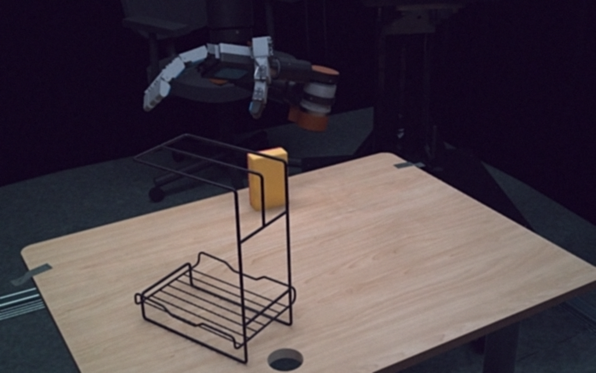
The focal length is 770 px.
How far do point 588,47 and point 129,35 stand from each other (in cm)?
175.7

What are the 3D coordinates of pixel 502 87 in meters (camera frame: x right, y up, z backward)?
(0.787, 0.380, -2.987)

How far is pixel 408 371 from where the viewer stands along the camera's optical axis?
200.6cm

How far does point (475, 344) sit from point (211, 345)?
44.65 inches

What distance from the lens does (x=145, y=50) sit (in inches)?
125.48

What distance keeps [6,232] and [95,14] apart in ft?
3.00

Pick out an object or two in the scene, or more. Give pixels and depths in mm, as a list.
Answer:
- black wire rack (289, 269): 1084 mm

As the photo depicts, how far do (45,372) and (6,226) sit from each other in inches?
35.45

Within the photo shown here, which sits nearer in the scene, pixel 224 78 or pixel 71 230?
pixel 224 78

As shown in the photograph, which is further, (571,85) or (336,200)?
(571,85)

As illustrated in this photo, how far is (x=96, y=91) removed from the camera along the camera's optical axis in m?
3.15

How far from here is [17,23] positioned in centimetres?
294.2

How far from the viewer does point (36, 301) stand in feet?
7.52

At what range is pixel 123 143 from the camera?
10.734ft

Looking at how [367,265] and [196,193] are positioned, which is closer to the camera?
[367,265]

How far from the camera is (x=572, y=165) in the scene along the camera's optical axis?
270.6cm

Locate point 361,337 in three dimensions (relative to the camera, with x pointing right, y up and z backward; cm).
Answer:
(9.1, -21.5, -110.2)

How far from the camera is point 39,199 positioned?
2971mm
